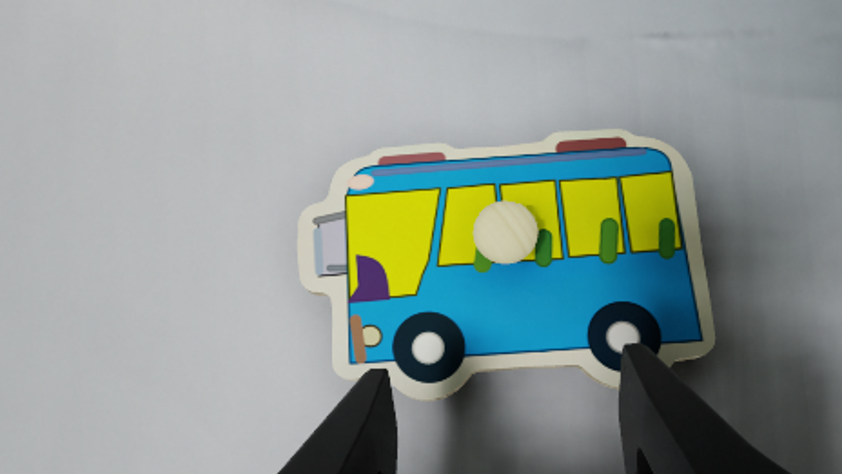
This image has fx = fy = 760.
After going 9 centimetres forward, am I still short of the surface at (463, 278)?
no
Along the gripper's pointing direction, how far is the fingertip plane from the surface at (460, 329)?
0.033 metres
